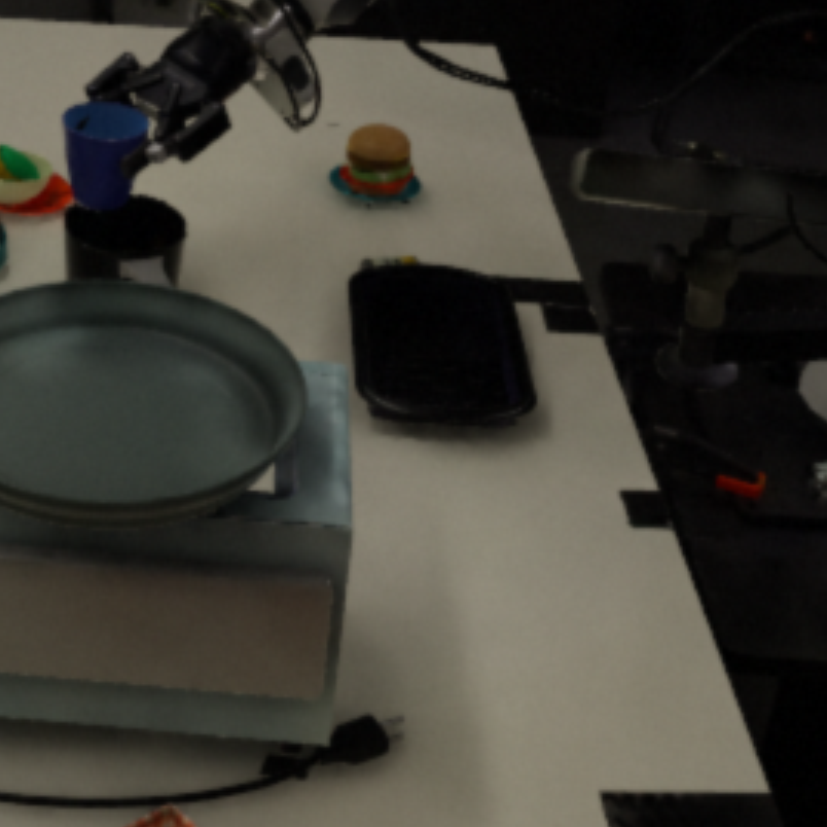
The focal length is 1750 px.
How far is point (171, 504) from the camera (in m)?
0.993
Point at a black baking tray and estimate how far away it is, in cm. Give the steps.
Pixel: (405, 371)
Edge pixels: (351, 345), (523, 345)
Size in the image = 523 - 351 = 172 px
Physical size: about 15.4 cm
Depth = focal length * physical size / size in the image = 1750 * 15.4 / 172 = 156.7 cm
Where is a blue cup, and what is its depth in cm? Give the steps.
Pixel: (97, 186)
Edge pixels: (106, 101), (106, 209)
Size in the image = 209 - 101 = 108 px
Physical size: about 10.2 cm
Depth = focal length * physical size / size in the image = 1750 * 10.2 / 108 = 165.3 cm
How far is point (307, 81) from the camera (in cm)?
161.6
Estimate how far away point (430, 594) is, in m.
1.296
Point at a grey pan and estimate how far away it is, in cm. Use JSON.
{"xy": [50, 384], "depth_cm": 114.5}
